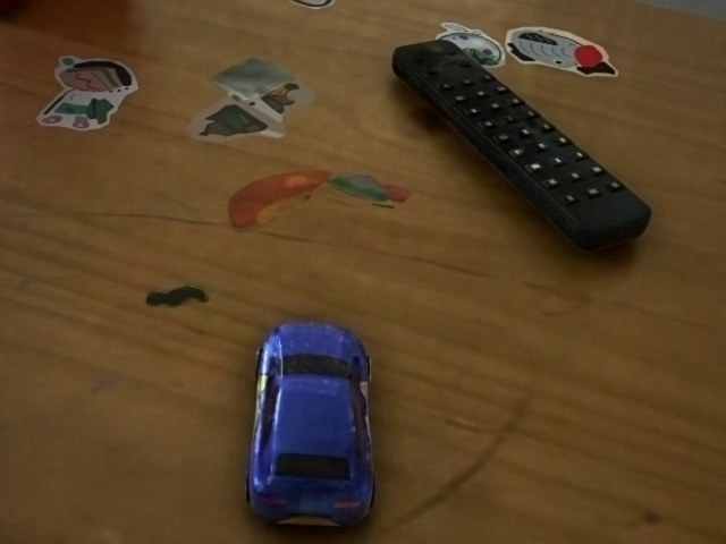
Between the black remote near 594,194 and the surface at 422,354, the greater distance from the camera belongs to the black remote near 594,194.
The range from the camera to the surface at 691,347 is 30.7 centimeters.
Relative to the camera, the surface at 469,136 sits at a depth of 38.1 centimeters.
The depth of the surface at 684,470 is 26.6 centimeters.
